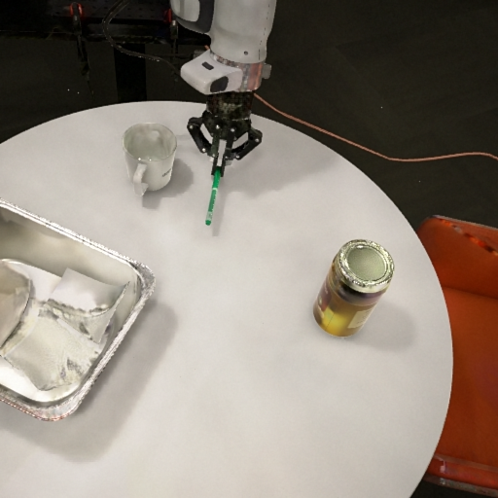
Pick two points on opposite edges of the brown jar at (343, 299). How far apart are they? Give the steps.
Physical size ≈ 8.5 cm
Edge pixels: (320, 287), (370, 314)
Size in the image = √((370 - 320)² + (314 - 287)²) = 57 px
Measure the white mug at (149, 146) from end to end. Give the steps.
Physical size ≈ 11.8 cm
Edge pixels: (144, 122), (159, 188)
Size in the image = √((159 - 144)² + (188 - 122)²) = 68 px
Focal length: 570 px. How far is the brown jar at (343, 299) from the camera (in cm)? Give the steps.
Distance from the camera = focal length × physical size / size in the image = 570 × 8.5 / 57 = 85.0 cm
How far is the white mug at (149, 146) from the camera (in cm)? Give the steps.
Distance from the camera = focal length × physical size / size in the image = 570 × 11.8 / 68 = 98.9 cm
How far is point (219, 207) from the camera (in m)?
1.039
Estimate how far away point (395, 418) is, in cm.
85.4
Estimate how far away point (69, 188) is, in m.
1.019
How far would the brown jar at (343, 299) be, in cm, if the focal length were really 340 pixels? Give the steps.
Distance from the camera = focal length × physical size / size in the image = 340 × 8.5 / 57 = 50.7 cm
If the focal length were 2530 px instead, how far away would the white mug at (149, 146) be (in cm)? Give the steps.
Distance from the camera = focal length × physical size / size in the image = 2530 × 11.8 / 68 = 439.0 cm
